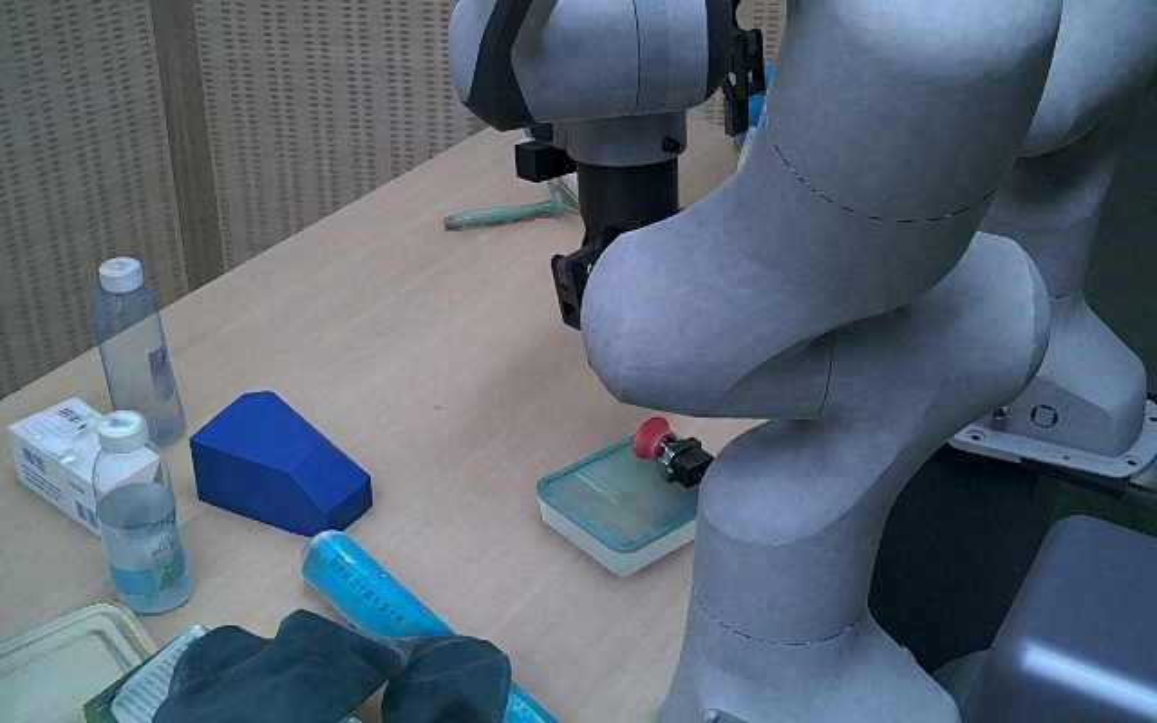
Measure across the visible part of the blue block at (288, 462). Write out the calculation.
Actual size ≈ 9.3 cm
Opposite edges: (242, 516), (316, 430)
Size in the image = √((316 - 242)² + (516 - 430)²) = 113 px
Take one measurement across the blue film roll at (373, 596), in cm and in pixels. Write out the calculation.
Actual size ≈ 4.4 cm
Opposite edges: (350, 623), (392, 576)
Size in the image = √((392 - 350)² + (623 - 576)²) = 63 px
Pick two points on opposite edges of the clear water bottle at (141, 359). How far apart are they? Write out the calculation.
Actual size ≈ 5.4 cm
Opposite edges: (103, 369), (167, 353)
Size in the image = √((167 - 103)² + (369 - 353)²) = 66 px
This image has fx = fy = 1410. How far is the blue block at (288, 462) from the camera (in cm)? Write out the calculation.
Distance from the camera = focal length × actual size / size in the image = 1410 × 9.3 / 113 = 116.0 cm
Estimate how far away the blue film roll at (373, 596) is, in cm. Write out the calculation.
Distance from the camera = focal length × actual size / size in the image = 1410 × 4.4 / 63 = 98.5 cm
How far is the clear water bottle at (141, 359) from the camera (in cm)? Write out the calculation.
Distance from the camera = focal length × actual size / size in the image = 1410 × 5.4 / 66 = 115.4 cm
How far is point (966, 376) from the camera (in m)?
0.740
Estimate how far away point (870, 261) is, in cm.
61.4
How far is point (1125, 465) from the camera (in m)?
1.223
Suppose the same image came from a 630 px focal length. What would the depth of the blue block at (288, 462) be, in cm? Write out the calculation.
Distance from the camera = focal length × actual size / size in the image = 630 × 9.3 / 113 = 51.8 cm
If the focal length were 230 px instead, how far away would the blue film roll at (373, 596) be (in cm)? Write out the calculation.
Distance from the camera = focal length × actual size / size in the image = 230 × 4.4 / 63 = 16.1 cm
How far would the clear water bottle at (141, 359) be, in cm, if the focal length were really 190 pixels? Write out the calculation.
Distance from the camera = focal length × actual size / size in the image = 190 × 5.4 / 66 = 15.5 cm
